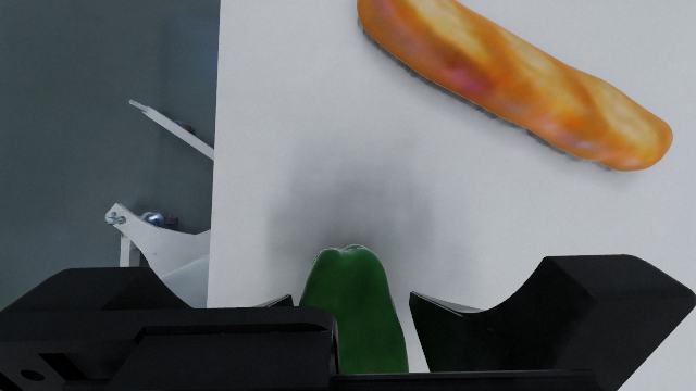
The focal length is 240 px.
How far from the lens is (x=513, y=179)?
8.21 inches

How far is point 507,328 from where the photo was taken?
6.3 centimetres

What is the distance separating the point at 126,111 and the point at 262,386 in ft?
3.988

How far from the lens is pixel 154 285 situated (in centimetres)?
5.2

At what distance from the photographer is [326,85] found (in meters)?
0.197

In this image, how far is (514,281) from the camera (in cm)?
20.5

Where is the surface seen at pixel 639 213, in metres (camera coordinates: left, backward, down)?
(-0.263, -0.218, 0.016)

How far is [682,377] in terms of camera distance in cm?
21.6

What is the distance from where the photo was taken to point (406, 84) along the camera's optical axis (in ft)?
0.666

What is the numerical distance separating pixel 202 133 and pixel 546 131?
1.017m

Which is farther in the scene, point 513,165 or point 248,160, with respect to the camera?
point 513,165

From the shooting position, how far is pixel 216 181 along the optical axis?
0.186 metres

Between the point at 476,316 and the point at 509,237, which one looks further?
the point at 509,237

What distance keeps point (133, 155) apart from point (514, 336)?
117.6cm

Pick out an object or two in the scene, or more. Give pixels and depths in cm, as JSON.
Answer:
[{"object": "orange brown baguette", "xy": [452, 41], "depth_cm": 16.9}]

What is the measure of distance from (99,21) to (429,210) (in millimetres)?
1363

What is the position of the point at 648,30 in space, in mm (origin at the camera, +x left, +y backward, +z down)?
(-281, -227, -154)

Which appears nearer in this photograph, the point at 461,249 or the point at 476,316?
the point at 476,316
